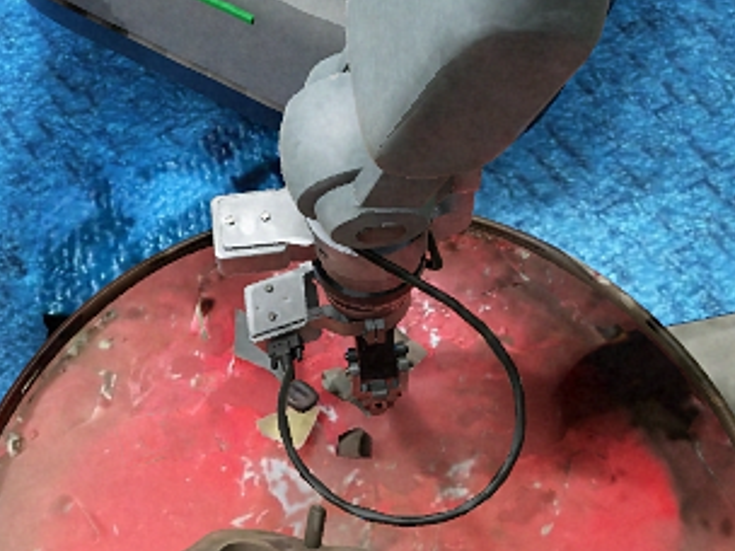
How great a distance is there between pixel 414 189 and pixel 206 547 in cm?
32.6

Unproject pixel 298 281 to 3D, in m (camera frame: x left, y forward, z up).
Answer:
(0.043, 1.005, -0.004)

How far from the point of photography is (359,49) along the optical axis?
2.502 ft

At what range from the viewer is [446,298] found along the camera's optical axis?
871 mm

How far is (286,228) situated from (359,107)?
160 mm

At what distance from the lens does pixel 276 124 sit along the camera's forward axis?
1.435 meters

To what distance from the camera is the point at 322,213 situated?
84.5cm

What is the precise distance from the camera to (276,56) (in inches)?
52.54

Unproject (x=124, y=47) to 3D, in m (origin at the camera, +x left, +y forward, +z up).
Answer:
(0.221, 1.465, 0.208)

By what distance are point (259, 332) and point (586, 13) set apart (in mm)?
399

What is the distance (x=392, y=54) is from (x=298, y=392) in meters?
0.453

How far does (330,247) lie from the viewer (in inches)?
35.42

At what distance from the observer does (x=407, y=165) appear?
2.526 ft

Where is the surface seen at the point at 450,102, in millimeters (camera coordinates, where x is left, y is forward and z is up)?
(-36, 710, 75)

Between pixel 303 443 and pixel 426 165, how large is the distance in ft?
1.299

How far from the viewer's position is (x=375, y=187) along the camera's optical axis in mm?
806

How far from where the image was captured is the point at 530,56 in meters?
0.678
